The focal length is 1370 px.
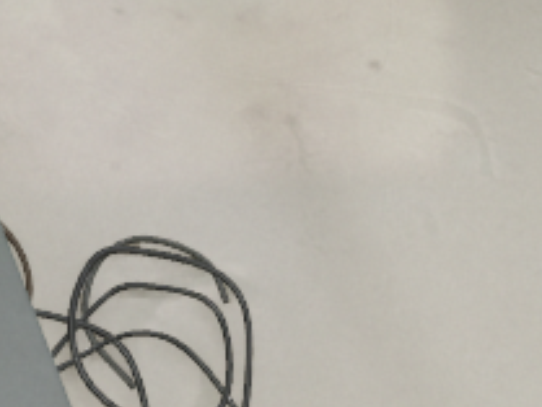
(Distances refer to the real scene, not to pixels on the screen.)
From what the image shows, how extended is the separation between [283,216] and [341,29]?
285 millimetres

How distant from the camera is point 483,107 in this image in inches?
68.88

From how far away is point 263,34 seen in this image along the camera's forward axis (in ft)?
5.556

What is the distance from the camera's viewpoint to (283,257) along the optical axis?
61.51 inches

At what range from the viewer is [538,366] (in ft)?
5.255

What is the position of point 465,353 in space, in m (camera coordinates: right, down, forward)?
(0.226, 0.175, 1.579)

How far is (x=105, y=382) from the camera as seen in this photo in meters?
1.430

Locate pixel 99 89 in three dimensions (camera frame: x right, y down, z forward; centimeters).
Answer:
(-19.7, -13.1, 158.7)

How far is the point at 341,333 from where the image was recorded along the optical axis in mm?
1541

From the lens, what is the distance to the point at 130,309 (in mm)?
1476

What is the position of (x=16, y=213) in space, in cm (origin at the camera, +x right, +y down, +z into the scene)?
(-27.5, 1.2, 148.6)

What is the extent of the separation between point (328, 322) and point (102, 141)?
0.328 meters

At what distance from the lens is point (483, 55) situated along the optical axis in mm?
1788

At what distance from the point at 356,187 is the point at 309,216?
76mm

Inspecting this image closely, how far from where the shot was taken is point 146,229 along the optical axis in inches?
60.05
